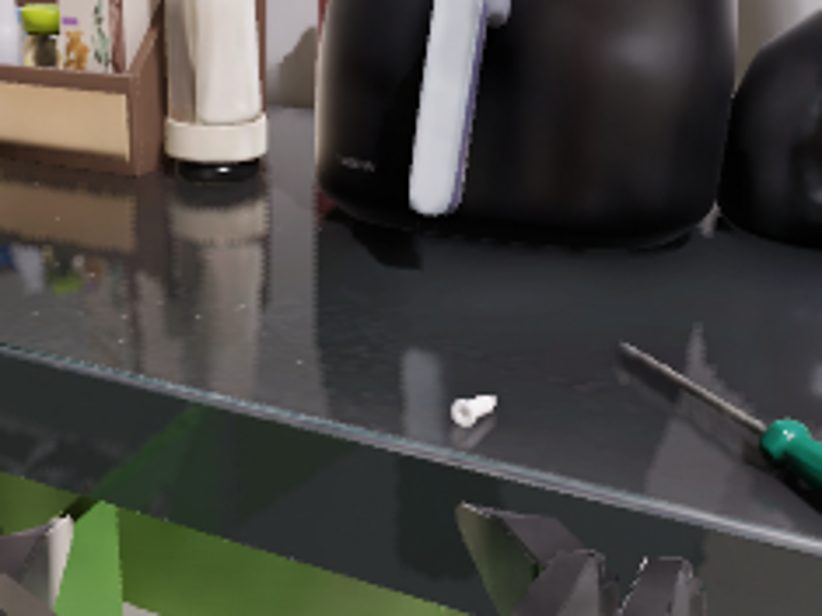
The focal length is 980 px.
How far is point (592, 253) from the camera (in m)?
0.601
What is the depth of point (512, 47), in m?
0.561
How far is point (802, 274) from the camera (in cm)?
56.9
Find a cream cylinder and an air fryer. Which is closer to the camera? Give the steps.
Cream cylinder: at (225, 110), depth ≈ 72.0 cm
Air fryer: at (459, 96), depth ≈ 52.2 cm
Compare the depths: 52.2 < 72.0
Closer to the camera: air fryer
